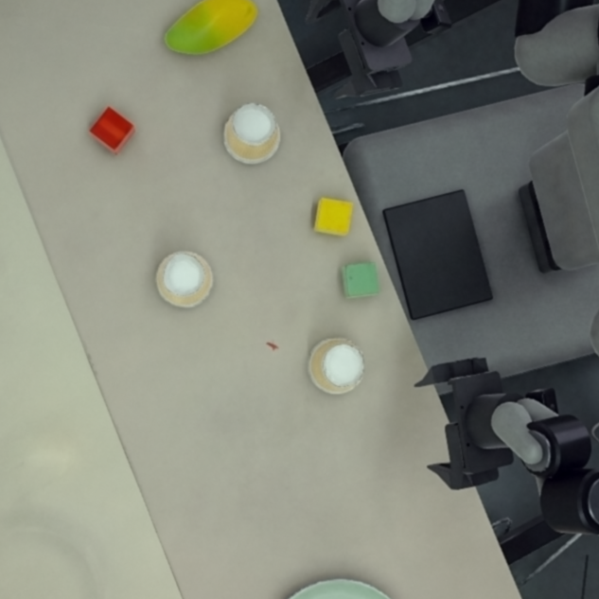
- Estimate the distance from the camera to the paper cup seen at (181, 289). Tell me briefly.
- Somewhere near 1.53 m.
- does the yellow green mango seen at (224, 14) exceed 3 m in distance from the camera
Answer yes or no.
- no
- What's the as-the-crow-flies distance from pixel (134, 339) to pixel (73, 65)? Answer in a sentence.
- It comes to 0.35 m.
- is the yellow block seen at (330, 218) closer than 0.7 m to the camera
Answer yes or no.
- no
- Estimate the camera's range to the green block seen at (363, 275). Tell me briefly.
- Somewhere near 1.59 m.
